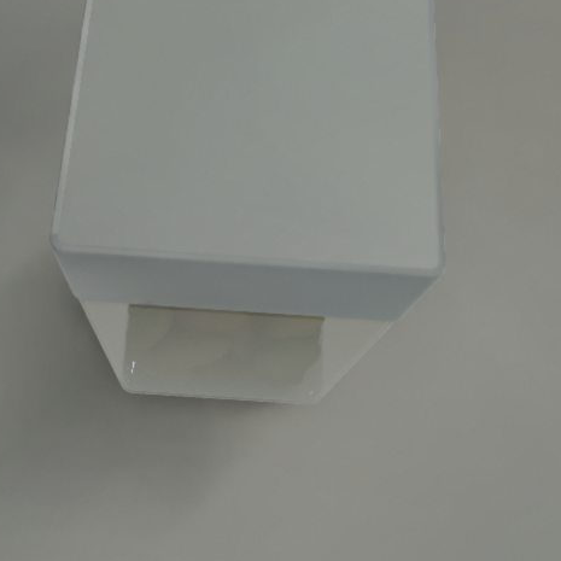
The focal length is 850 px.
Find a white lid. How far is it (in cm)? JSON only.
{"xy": [263, 117], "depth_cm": 12.9}
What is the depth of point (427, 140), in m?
0.13
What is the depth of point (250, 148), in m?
0.13
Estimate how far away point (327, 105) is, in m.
0.13
